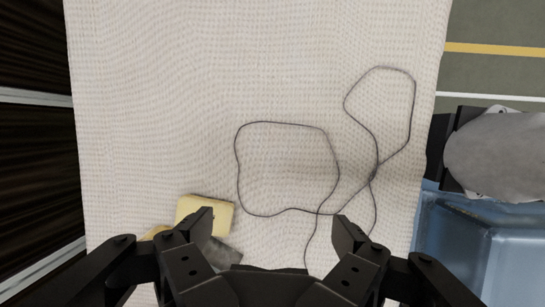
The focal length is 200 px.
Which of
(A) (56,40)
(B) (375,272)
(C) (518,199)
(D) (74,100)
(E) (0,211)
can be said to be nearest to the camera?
(B) (375,272)

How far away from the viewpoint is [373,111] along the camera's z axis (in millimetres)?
384

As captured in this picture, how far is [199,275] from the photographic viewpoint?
6.4cm

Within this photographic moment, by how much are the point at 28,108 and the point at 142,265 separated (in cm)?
89.7

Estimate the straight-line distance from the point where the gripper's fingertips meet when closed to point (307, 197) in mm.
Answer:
281

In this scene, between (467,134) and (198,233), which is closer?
(198,233)

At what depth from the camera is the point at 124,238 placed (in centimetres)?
8.8

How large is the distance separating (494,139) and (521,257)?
0.896 feet

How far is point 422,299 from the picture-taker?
83mm

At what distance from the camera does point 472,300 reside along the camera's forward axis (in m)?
0.07

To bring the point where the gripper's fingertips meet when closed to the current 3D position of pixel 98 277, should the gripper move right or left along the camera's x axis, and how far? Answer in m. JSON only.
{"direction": "left", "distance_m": 0.061}

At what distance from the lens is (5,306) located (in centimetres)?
49.4

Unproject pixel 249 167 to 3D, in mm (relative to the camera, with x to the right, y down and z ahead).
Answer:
(-47, 28, 407)

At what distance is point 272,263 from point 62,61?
34.04 inches

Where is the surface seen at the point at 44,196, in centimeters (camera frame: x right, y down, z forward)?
(-69.9, 13.1, 60.0)

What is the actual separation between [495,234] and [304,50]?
1.734 ft

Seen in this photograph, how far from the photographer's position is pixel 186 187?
0.42 metres

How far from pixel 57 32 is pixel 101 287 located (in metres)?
0.83

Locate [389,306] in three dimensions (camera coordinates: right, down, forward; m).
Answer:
(0.266, 0.347, 0.444)

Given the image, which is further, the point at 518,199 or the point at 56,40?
the point at 56,40

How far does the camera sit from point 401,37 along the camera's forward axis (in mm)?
364

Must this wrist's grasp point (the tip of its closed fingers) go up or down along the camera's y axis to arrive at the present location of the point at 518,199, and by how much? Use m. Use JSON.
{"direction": "down", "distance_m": 0.024}

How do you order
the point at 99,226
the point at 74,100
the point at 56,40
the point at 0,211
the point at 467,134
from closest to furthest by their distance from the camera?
the point at 467,134
the point at 74,100
the point at 99,226
the point at 0,211
the point at 56,40

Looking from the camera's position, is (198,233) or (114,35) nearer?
(198,233)

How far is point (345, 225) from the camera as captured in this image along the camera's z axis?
0.12 m

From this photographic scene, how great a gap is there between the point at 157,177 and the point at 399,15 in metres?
0.57

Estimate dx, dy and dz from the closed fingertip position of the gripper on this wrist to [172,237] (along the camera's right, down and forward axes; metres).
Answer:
(-0.048, -0.009, -0.052)
